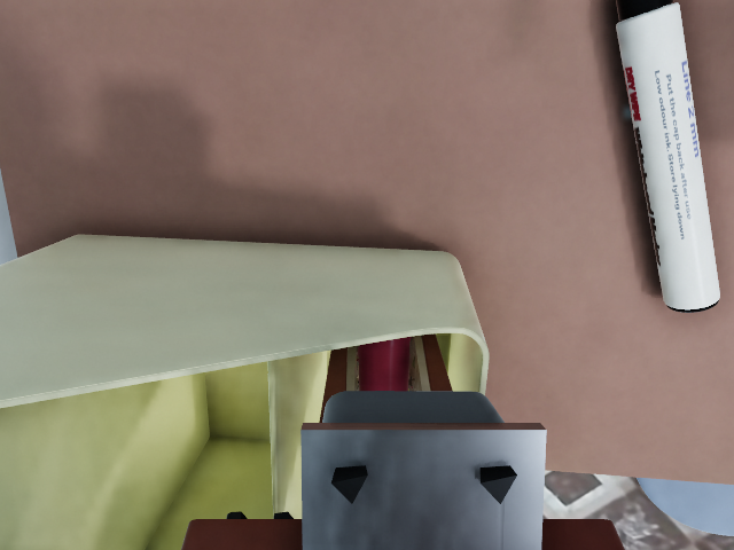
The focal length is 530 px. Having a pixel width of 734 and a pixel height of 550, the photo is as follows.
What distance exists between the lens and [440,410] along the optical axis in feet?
0.224

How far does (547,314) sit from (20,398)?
6.41 inches

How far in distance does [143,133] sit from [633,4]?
0.158 meters

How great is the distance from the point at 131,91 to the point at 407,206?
0.102 metres

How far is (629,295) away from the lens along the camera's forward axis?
19.0 centimetres

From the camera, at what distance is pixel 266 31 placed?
17.1 centimetres

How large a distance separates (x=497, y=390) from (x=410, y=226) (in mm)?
73

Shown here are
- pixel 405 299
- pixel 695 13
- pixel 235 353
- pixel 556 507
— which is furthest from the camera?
pixel 556 507

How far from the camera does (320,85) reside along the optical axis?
175 mm

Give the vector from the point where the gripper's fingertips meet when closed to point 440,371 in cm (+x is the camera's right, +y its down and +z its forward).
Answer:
(1.4, 0.0, -2.4)

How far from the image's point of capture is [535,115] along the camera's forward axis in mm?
173

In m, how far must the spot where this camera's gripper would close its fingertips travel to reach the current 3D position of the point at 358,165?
0.067

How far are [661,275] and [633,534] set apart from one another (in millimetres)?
1217

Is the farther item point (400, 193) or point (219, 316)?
point (400, 193)

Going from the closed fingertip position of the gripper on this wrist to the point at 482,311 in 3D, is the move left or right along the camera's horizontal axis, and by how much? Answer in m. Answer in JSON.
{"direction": "right", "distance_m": 0.038}

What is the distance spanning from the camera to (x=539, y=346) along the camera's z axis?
19.8cm

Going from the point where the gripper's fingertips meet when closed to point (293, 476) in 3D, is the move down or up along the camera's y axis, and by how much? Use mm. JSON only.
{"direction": "down", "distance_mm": 32}

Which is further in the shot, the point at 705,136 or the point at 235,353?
the point at 705,136

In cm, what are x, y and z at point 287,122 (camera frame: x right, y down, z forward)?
(-2.7, -5.2, 17.9)

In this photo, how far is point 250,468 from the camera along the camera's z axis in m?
0.203

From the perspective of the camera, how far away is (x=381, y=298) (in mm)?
140

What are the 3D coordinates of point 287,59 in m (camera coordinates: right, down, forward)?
(-0.026, -0.070, 0.173)

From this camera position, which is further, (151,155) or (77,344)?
(151,155)

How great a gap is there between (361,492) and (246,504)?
0.472 ft

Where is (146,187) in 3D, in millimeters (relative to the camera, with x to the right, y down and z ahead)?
(-80, -32, 190)

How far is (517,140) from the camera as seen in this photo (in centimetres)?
17.6

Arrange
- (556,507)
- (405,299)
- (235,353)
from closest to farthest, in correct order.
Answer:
(235,353)
(405,299)
(556,507)
